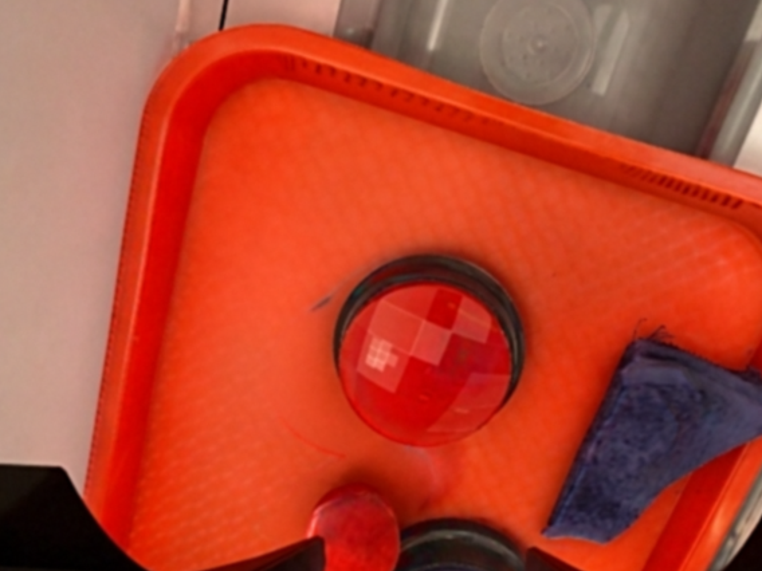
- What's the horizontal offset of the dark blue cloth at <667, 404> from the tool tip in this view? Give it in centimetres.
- 10.1 cm to the right
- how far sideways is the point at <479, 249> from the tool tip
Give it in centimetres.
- 2.0 cm to the right
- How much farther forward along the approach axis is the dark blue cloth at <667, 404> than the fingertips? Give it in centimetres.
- Roughly 7.0 cm
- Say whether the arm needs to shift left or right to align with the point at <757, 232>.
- Right
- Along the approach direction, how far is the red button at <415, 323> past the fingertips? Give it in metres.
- Roughly 0.059 m
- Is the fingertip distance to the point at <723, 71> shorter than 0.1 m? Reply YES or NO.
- NO
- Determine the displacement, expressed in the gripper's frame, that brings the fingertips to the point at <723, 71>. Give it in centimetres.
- 12.2 cm to the right / 14.3 cm up / 11.9 cm forward
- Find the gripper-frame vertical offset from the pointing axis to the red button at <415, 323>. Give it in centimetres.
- 4.9 cm up
